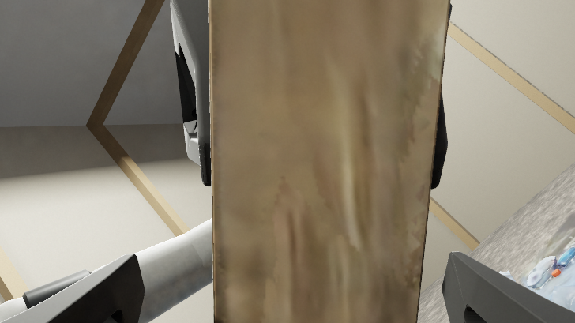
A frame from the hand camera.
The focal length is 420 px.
1. Need the left-right offset of point (x=310, y=155) wrt the fingertips. Measure in m.
Right: 0.004m
2. Could you tell me the side and height adjustment to line the gripper up with point (x=407, y=11) in m?
Right: 0.027m / up: 0.065m
3. How far must you still advance to be level with point (x=310, y=155) in m?
0.006m
